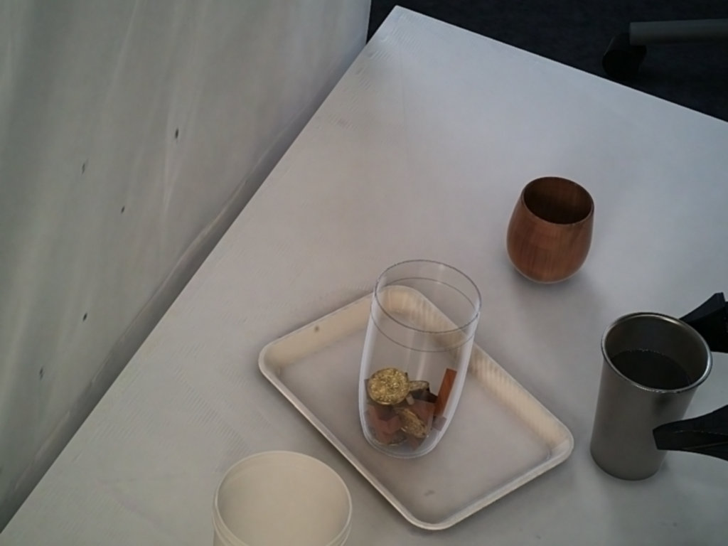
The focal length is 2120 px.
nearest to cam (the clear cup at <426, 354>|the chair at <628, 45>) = The clear cup.
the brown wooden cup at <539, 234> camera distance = 1.87 m.
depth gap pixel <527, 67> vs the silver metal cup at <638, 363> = 0.41 m.
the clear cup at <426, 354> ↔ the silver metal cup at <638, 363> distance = 0.20 m.
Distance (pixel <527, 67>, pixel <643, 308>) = 0.35 m.
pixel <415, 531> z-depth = 1.70 m.
